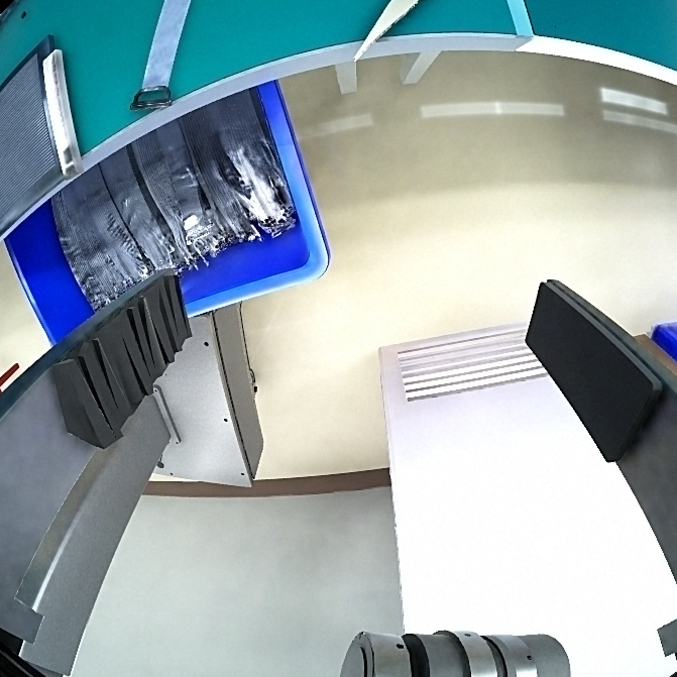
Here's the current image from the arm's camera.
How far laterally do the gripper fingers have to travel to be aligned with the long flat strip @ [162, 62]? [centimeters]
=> left 10.0
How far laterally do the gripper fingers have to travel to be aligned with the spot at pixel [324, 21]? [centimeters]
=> left 1.7
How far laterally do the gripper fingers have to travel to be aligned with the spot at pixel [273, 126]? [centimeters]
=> left 7.3
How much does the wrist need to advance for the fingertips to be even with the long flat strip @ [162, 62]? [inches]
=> 3.4
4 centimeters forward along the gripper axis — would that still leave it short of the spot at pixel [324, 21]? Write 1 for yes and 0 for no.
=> 1
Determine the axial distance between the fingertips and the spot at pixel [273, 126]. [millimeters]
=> 223
